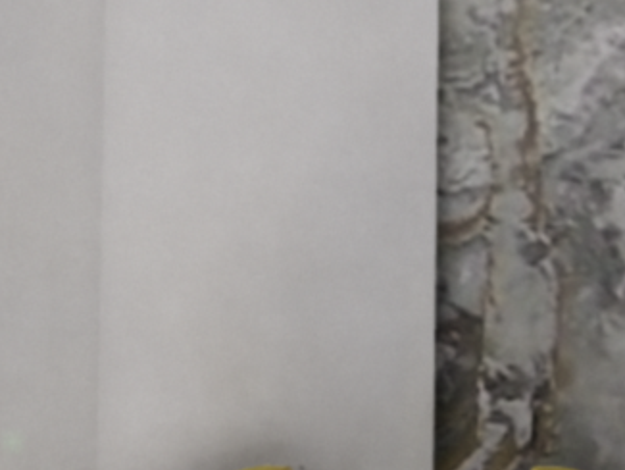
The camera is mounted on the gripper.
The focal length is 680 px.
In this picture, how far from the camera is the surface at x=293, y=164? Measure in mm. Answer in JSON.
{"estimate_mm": 109}

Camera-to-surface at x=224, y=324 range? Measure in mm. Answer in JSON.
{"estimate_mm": 108}

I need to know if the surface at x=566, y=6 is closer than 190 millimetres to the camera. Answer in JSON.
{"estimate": true}

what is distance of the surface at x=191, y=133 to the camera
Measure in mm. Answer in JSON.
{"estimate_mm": 106}

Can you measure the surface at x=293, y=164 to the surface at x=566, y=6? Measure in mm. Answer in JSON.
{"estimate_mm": 54}

